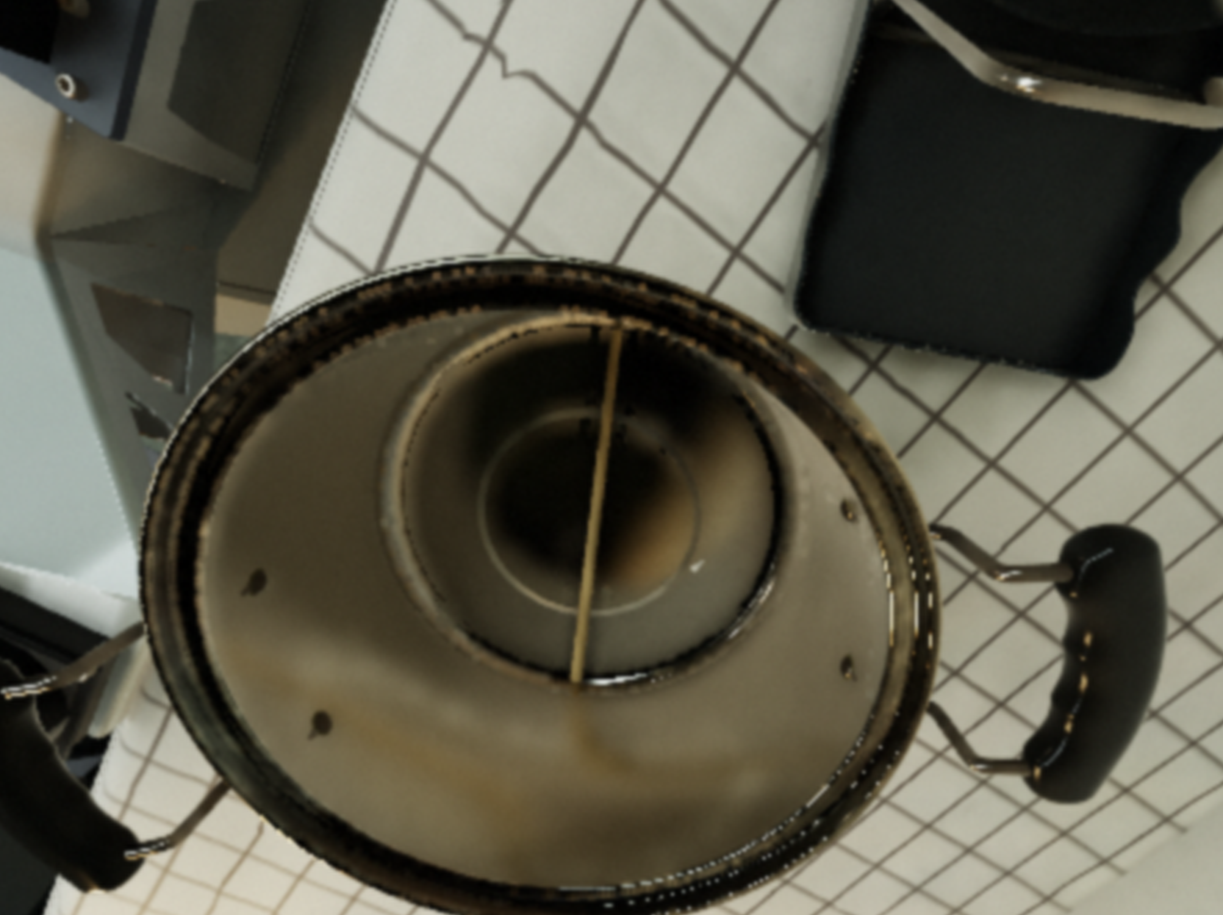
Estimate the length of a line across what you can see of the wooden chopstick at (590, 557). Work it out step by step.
Actual size: about 18.1 cm
Edges: (576, 681), (616, 330)
Size in the image = sqrt((616 - 576)^2 + (681 - 330)^2) = 353 px
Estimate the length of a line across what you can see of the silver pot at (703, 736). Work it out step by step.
Actual size: about 26.1 cm
Edges: (138, 558), (1167, 643)
Size in the image = sqrt((1167 - 138)^2 + (643 - 558)^2) = 1033 px
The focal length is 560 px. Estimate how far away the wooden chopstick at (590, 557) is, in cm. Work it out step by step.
Depth = focal length * actual size / size in the image = 560 * 18.1 / 353 = 28.7 cm
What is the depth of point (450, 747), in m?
0.25
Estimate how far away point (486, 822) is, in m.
0.23
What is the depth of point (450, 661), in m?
0.29
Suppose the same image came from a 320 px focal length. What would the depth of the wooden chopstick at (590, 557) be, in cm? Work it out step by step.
Depth = focal length * actual size / size in the image = 320 * 18.1 / 353 = 16.4 cm
